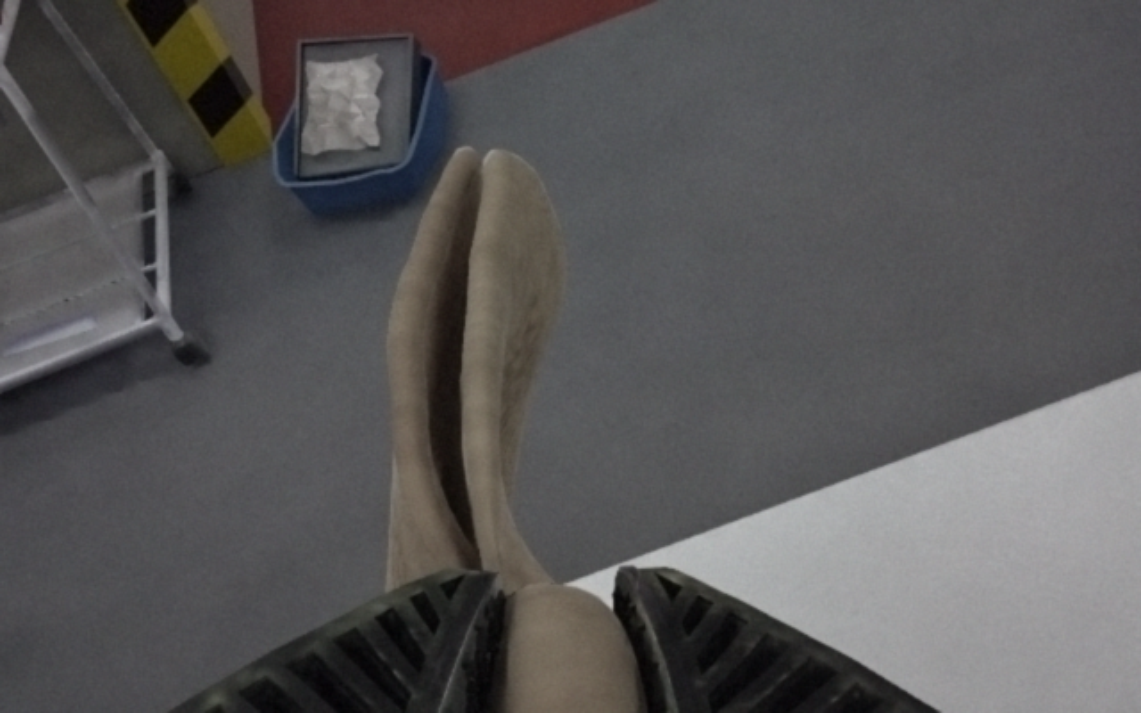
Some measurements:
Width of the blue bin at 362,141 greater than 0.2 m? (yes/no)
yes
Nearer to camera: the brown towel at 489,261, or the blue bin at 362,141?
the brown towel
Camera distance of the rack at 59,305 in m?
1.93 m
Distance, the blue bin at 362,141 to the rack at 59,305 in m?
0.51 m
